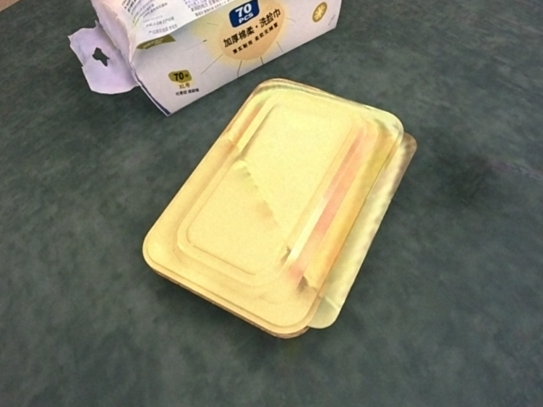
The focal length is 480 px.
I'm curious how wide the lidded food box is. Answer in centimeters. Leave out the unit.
14

